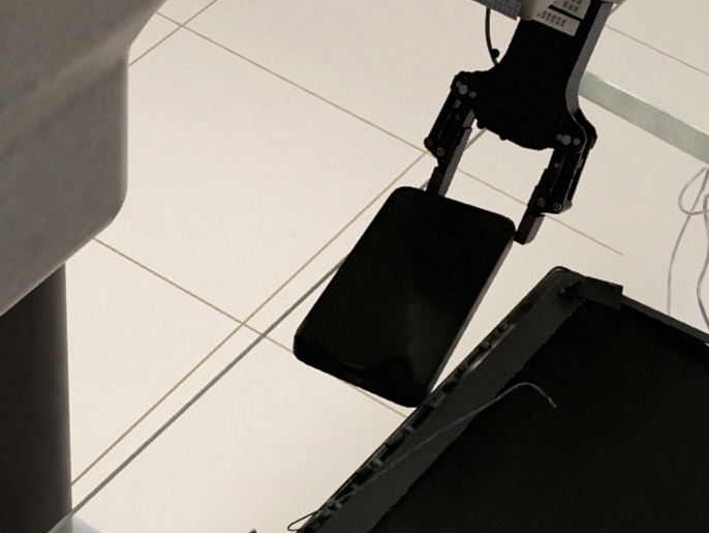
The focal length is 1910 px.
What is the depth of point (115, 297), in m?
2.303
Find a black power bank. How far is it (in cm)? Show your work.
Position in the image: (360, 329)
Edges: (346, 257), (468, 325)
Apparent size = sqrt((468 - 346)^2 + (325 - 257)^2) = 140 px
Real size ≈ 8.3 cm
Distance = focal length * real size / apparent size = 1910 * 8.3 / 140 = 113.2 cm
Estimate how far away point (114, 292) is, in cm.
230.8
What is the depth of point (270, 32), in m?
2.676
